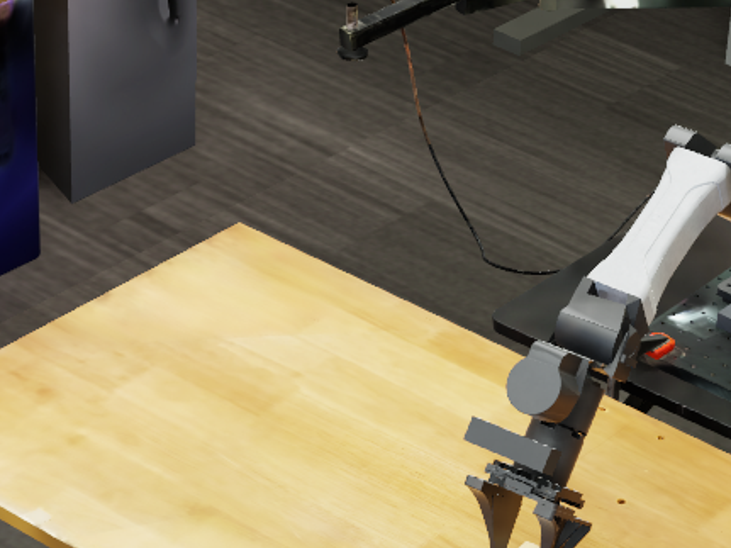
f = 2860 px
Could you estimate how far the spot at pixel 14,542 is from the camera? Use m. Tell me briefly. Answer: About 4.18 m.
Tell me how far into the scene the spot at pixel 65,350 sits, measured from the camera. Use m. Tell me briefly. Answer: 3.19 m, roughly.
I'm wondering how far the spot at pixel 14,542 is from the spot at pixel 178,475. Use m. Tell me briefly. Answer: Somewhere around 1.24 m.
I'm wondering how far the spot at pixel 65,350 is from the spot at pixel 239,523. Use m. Tell me briefly. Answer: That's roughly 0.38 m.
How far back from the lens is the spot at pixel 178,475? Use m. Tell me briefly. Answer: I'd say 2.99 m.
Report the point-to-point distance between the spot at pixel 414,389 and the spot at pixel 219,267. Use m. Tell me briefly. Answer: Around 0.33 m, point to point.
